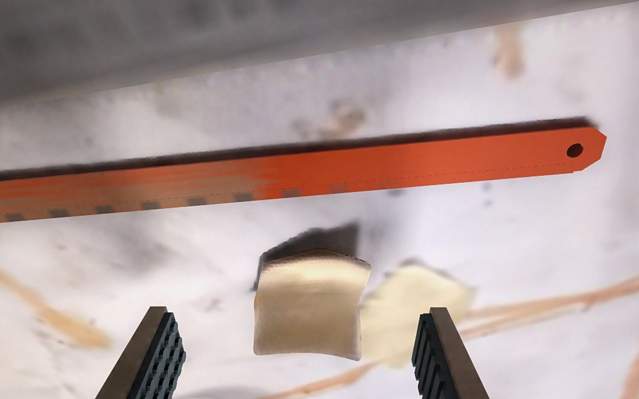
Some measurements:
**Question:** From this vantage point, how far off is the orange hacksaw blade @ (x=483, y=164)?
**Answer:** Somewhere near 3.9 inches.

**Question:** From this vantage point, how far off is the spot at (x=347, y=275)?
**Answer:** Somewhere near 4.6 inches.

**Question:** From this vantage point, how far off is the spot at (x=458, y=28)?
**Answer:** Somewhere near 3.2 inches.

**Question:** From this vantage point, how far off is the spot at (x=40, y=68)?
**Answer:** Somewhere near 3.4 inches.

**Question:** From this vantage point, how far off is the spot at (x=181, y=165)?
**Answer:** Somewhere near 3.9 inches.

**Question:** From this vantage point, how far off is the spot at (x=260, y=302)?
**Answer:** Somewhere near 4.9 inches.

